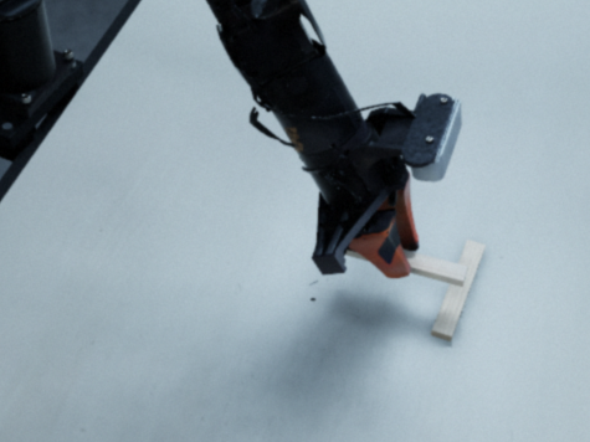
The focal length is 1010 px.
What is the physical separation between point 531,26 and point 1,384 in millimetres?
690

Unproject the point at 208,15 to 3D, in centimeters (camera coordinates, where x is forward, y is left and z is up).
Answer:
(110.5, 9.4, 22.4)

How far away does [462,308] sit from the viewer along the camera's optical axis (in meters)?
0.851

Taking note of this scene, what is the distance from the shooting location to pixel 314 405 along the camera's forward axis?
2.593 feet

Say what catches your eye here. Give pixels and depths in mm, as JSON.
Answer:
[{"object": "plain wooden stick", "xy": [460, 273], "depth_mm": 826}]

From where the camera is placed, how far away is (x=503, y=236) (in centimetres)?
91.8

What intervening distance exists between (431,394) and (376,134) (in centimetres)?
21.2

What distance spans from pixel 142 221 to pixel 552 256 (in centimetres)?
36.9

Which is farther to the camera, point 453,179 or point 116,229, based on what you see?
point 453,179

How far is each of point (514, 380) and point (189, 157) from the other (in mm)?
367

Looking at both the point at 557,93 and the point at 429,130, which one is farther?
the point at 557,93

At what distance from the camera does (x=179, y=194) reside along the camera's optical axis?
3.047 ft

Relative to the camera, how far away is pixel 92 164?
0.947 m

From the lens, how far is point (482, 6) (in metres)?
1.150

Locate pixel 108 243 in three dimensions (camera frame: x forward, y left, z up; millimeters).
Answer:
(886, 160, -20)

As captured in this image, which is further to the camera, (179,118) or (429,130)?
(179,118)

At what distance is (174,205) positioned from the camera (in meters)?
0.919

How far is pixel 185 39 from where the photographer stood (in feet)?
3.530
